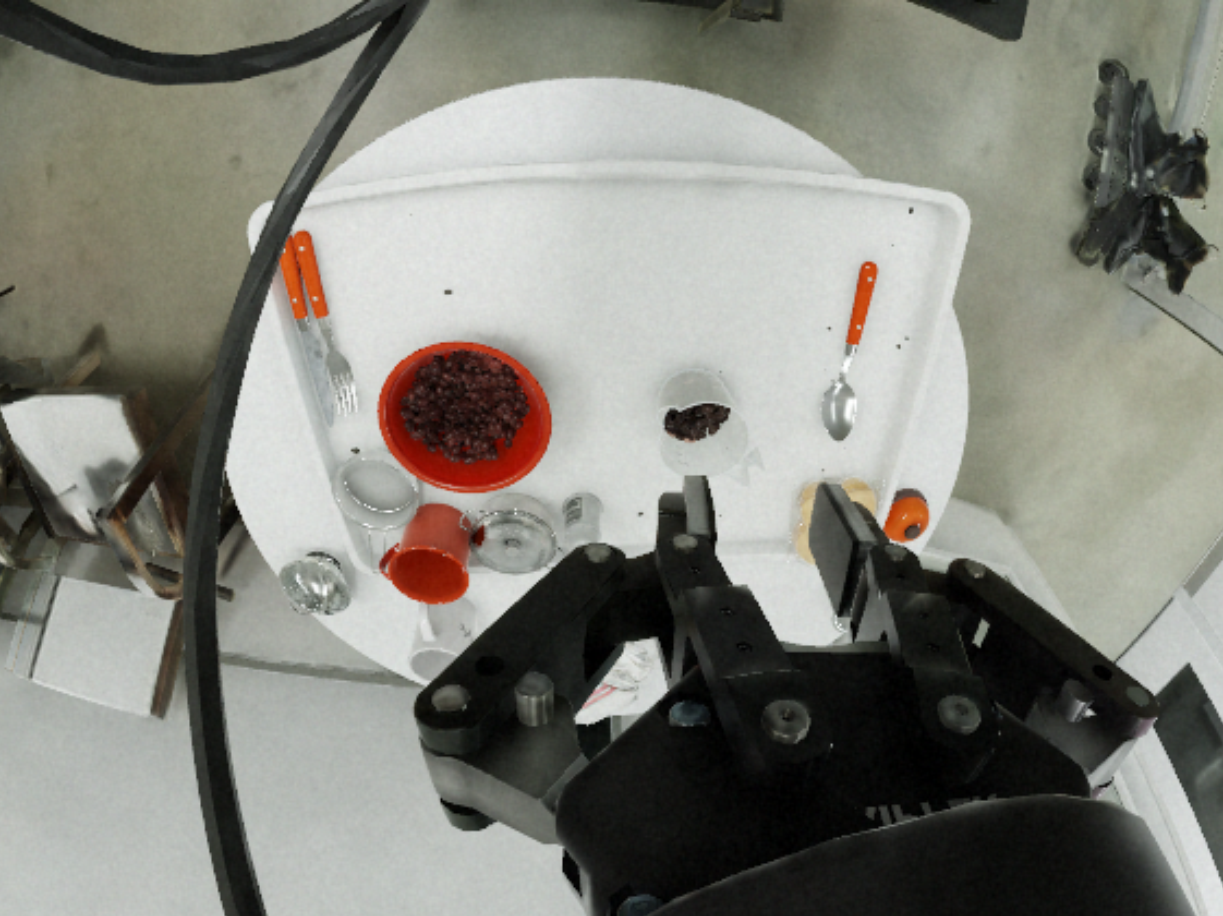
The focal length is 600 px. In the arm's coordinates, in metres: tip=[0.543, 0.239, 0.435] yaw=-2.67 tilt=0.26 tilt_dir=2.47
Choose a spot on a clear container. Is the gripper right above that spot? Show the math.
Clear container: at (685, 459)
Going straight down, the gripper lands at: (647, 215)
Gap right in the picture ≈ 0.039 m
Gap up in the picture ≈ -0.219 m
Picture right, in the arm's axes = (cos(yaw), sin(yaw)) = (cos(-2.67), sin(-2.67)) = (-0.891, -0.454)
Picture up, in the arm's axes = (-sin(yaw), cos(yaw)) = (0.454, -0.891)
Move = gap right × picture right + gap up × picture up = 0.039 × (-0.891, -0.454) + (-0.219) × (0.454, -0.891) = (-0.134, 0.177) m
New position = tip + move = (0.543, 0.239) + (-0.134, 0.177) = (0.409, 0.416) m
Distance to move = √((-0.134)² + 0.177²) = 0.222 m
Lined up (within 0.02 m)? 0.222 ≥ 0.02, so no
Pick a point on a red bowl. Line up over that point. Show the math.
Red bowl: at (498, 472)
Going straight down, the gripper lands at: (647, 215)
Gap right in the picture ≈ -0.143 m
Gap up in the picture ≈ -0.239 m
Picture right, in the arm's axes = (cos(yaw), sin(yaw)) = (cos(-2.67), sin(-2.67)) = (-0.891, -0.454)
Picture up, in the arm's axes = (-sin(yaw), cos(yaw)) = (0.454, -0.891)
Move = gap right × picture right + gap up × picture up = -0.143 × (-0.891, -0.454) + (-0.239) × (0.454, -0.891) = (0.019, 0.278) m
New position = tip + move = (0.543, 0.239) + (0.019, 0.278) = (0.562, 0.517) m
Distance to move = √(0.019² + 0.278²) = 0.279 m
Lined up already (within 0.02 m)? 0.279 ≥ 0.02, so no
